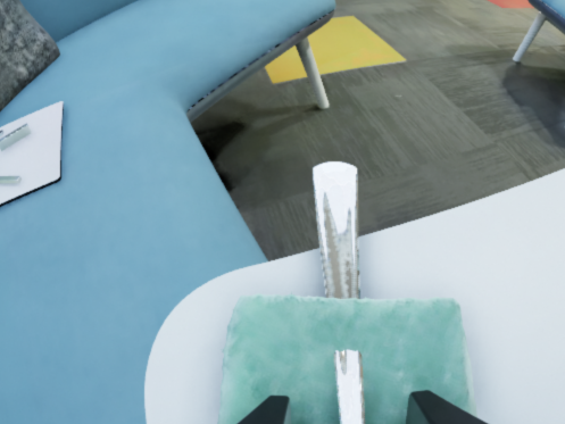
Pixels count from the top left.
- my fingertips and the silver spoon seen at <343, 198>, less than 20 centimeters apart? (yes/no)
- Yes
